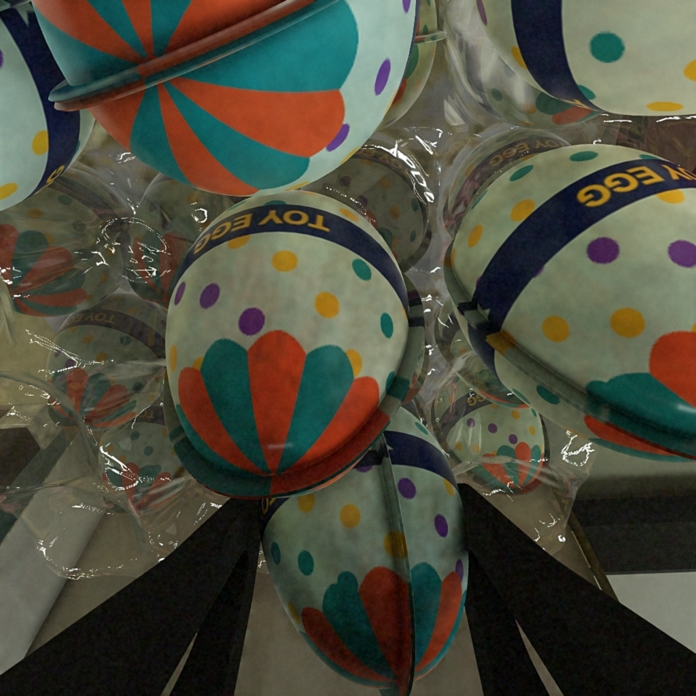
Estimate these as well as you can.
Which is farther out, pixel (x=255, y=503) or the toy egg located at (x=328, y=370)?
A) the toy egg located at (x=328, y=370) B) pixel (x=255, y=503)
B) pixel (x=255, y=503)

What's the depth of pixel (x=256, y=334) in this frame?
A) 2.2 inches B) 1.4 inches
A) 2.2 inches

Which lies at the greater depth: pixel (x=179, y=126) or pixel (x=519, y=187)?
A) pixel (x=179, y=126) B) pixel (x=519, y=187)
B) pixel (x=519, y=187)

Give the depth of pixel (x=78, y=120) relative to the camera.
A) 2.9 inches B) 12.7 inches C) 6.0 inches D) 26.8 inches
A) 2.9 inches

Calculate the distance from pixel (x=255, y=503) to the toy egg located at (x=328, y=370).
A) 2.3 inches B) 3.5 inches
A) 2.3 inches

